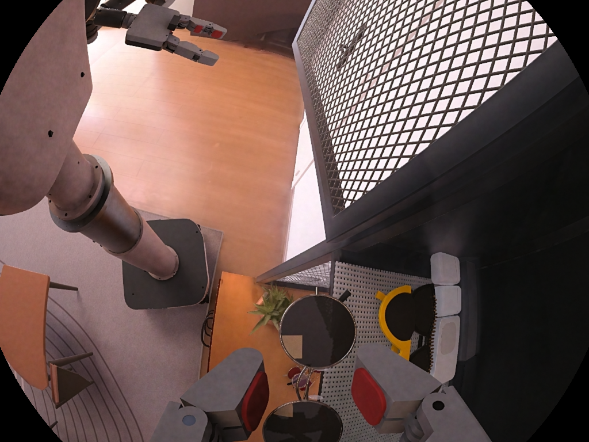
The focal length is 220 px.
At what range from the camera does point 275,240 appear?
156.3cm

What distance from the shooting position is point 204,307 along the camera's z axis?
48.62 inches

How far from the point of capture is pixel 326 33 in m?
0.198

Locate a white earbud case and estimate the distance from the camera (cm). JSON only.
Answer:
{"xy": [450, 268], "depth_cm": 25.2}

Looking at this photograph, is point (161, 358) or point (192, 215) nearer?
point (161, 358)

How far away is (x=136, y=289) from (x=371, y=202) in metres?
1.235

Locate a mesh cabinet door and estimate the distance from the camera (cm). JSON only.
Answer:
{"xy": [428, 175], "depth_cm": 10.3}

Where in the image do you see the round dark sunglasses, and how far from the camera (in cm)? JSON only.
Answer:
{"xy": [309, 319], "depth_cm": 12.9}

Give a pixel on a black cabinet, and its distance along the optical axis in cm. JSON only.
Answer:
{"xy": [397, 265], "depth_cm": 24.4}

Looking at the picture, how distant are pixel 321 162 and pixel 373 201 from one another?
0.295 ft

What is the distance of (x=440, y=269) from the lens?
0.245 m

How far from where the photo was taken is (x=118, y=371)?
855 millimetres

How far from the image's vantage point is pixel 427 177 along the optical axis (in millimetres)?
104

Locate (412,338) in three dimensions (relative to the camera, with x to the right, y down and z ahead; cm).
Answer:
(14.3, 14.3, 21.5)

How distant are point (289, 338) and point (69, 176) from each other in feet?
1.236

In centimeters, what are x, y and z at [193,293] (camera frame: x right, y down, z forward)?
(-52.9, 37.8, 103.1)

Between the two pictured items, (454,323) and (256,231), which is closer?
(454,323)

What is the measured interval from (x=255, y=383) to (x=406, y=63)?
20.6 centimetres

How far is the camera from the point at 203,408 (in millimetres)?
65

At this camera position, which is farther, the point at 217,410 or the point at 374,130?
the point at 374,130

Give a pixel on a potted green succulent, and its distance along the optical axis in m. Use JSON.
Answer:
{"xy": [274, 300], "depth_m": 0.549}

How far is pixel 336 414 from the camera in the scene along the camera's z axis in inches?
3.82

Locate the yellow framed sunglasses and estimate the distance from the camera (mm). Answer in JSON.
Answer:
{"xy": [404, 310], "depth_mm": 194}
